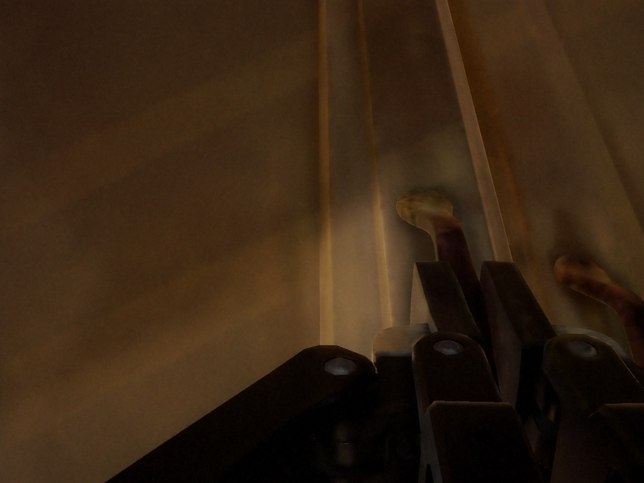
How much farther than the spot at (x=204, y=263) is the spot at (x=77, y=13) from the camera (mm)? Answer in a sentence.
Relative to the camera, the spot at (x=77, y=13) is deeper than the spot at (x=204, y=263) by 94 mm.
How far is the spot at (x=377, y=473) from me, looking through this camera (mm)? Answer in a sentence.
The camera sees the spot at (x=377, y=473) at a depth of 119 mm.
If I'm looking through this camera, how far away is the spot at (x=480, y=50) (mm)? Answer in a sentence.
Relative to the camera, the spot at (x=480, y=50) sits at a depth of 326 mm.
